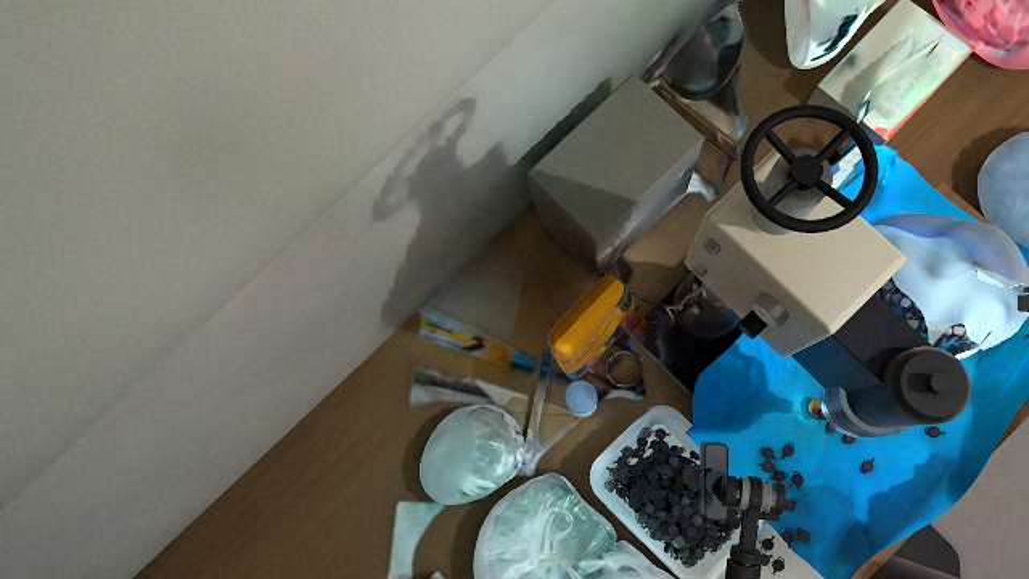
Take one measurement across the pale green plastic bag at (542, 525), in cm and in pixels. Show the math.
Actual size ≈ 28.0 cm
Opposite edges: (482, 525), (610, 525)
Size in the image = 610 - 482 = 128 px
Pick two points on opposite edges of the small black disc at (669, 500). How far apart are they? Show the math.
Actual size ≈ 28.4 cm
Opposite edges: (620, 456), (721, 547)
Size in the image = √((721 - 620)² + (547 - 456)²) = 136 px
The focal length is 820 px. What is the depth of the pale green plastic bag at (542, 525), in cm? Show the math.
Depth = focal length × actual size / size in the image = 820 × 28.0 / 128 = 179.4 cm
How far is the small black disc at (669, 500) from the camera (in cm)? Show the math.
Depth = focal length × actual size / size in the image = 820 × 28.4 / 136 = 171.2 cm
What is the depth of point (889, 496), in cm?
170.0
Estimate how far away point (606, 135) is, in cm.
163.1
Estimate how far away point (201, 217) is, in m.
1.029
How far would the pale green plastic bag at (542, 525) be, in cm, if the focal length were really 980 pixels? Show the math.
Depth = focal length × actual size / size in the image = 980 × 28.0 / 128 = 214.4 cm
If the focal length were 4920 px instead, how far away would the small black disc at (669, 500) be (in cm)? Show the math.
Depth = focal length × actual size / size in the image = 4920 × 28.4 / 136 = 1027.4 cm
